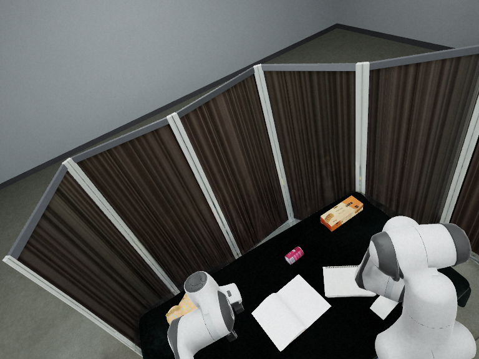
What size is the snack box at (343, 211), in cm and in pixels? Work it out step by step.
Physical size ≈ 23.2 cm
Opposite edges: (324, 224), (359, 201)
Size in pixels = √((359 − 324)² + (224 − 201)²) = 42 px
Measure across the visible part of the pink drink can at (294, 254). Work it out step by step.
Physical size ≈ 9.8 cm
Opposite edges: (286, 261), (301, 249)
Size in pixels = √((301 − 286)² + (261 − 249)²) = 19 px
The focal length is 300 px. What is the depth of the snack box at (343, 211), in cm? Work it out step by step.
Distance = focal length × physical size / size in pixels = 300 × 23.2 / 42 = 165.7 cm
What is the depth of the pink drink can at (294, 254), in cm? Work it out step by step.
Distance = focal length × physical size / size in pixels = 300 × 9.8 / 19 = 154.7 cm
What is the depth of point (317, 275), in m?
1.436
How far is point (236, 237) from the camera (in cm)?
204.1
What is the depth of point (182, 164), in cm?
153.8
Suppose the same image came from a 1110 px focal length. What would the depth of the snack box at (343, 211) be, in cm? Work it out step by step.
Distance = focal length × physical size / size in pixels = 1110 × 23.2 / 42 = 613.1 cm
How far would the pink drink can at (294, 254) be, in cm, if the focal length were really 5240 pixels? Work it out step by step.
Distance = focal length × physical size / size in pixels = 5240 × 9.8 / 19 = 2702.7 cm
